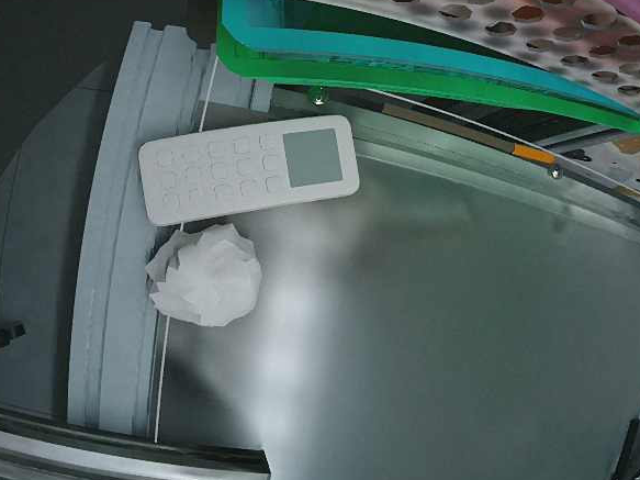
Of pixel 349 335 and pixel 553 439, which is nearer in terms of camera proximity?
pixel 349 335

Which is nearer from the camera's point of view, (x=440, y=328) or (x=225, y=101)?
(x=225, y=101)

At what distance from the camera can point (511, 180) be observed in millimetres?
282

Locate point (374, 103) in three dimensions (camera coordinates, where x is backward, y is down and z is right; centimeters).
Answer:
(-30.8, -9.9, 4.0)

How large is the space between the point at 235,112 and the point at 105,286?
0.398 ft

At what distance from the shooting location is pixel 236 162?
21.3 cm

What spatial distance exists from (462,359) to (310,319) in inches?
4.26

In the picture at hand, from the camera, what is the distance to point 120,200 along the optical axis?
0.747ft

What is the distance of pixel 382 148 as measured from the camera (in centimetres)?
25.4

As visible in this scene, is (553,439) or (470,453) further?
(553,439)

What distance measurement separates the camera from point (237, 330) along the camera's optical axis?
23.4cm

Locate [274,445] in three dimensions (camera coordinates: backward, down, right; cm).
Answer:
(-23.8, 12.1, -2.6)

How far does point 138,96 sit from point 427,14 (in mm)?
177

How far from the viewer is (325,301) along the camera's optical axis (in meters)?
0.247

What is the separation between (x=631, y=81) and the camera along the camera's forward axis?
128mm

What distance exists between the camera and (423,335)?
0.263 metres

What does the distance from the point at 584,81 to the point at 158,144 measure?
0.631 ft
